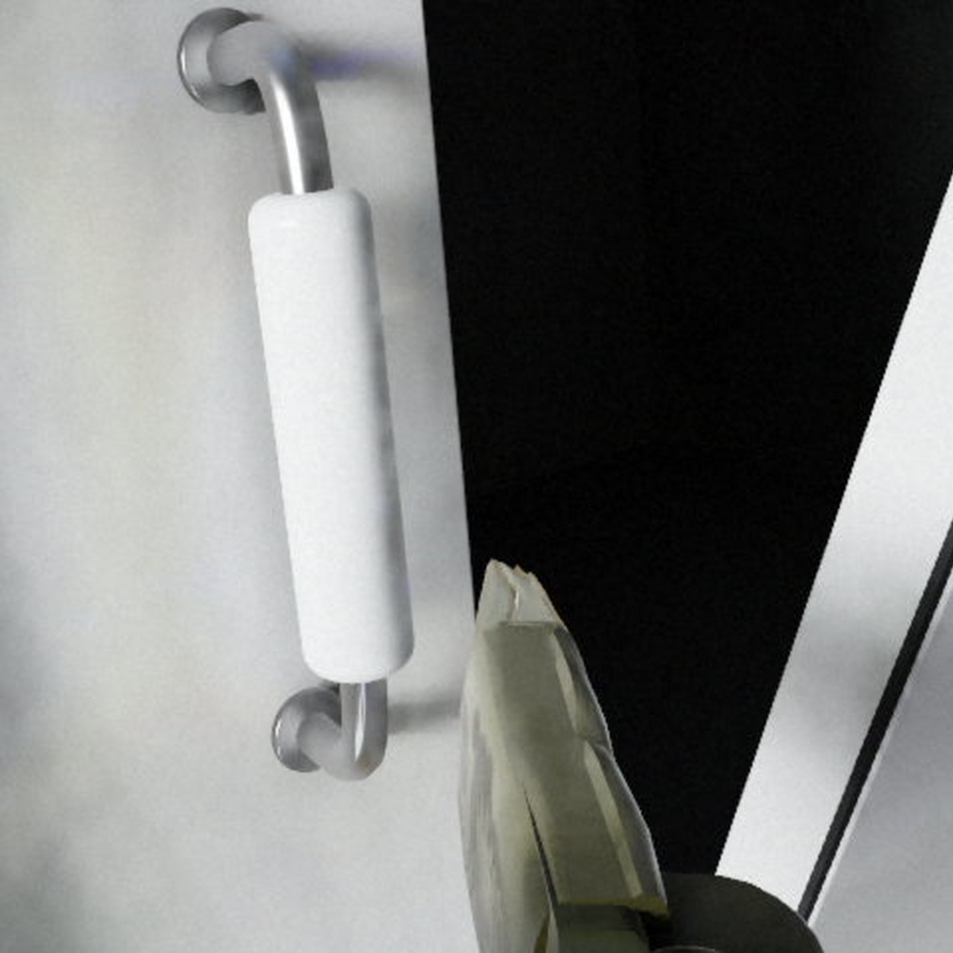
**Tell me the sideways distance I'd have to cover to line up with point x=447, y=396.
Options: right: 3.6 cm | left: 3.6 cm**
right: 3.6 cm

**Is point x=447, y=396 still farther away than 7.7 cm along the line the tool tip is pointing?
Options: No | Yes**
Yes

**How much should the claw move across and up or down to aim at point x=195, y=695?
Options: left: 0.9 cm, then up: 5.8 cm | left: 0.9 cm, then down: 5.8 cm**
left: 0.9 cm, then down: 5.8 cm

